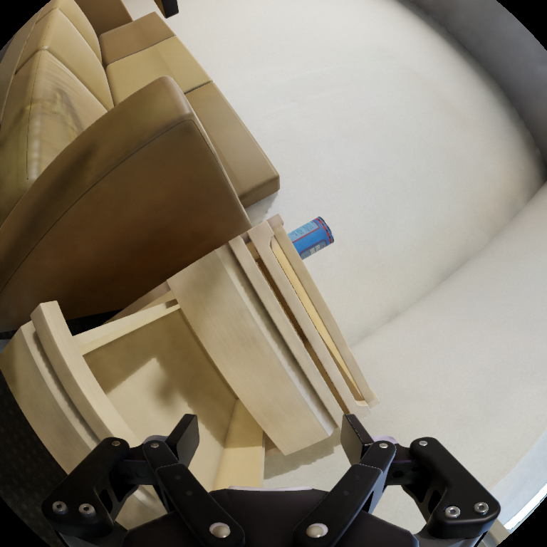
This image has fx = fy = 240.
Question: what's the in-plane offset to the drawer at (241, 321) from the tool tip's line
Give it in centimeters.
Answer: The offset is 4.7 centimetres to the left and 4.5 centimetres up.

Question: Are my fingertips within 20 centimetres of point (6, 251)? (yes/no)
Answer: No.

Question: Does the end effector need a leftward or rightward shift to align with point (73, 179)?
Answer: Should be left.

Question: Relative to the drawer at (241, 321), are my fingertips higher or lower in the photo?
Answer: The fingertips are lower in the photo.

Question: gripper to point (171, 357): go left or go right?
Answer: For point (171, 357), it's left.

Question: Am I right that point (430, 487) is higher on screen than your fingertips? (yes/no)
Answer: No.

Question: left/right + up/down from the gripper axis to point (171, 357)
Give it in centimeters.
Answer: To center point (171, 357) on the tool axis, the gripper moves 21.5 centimetres to the left and 4.9 centimetres down.

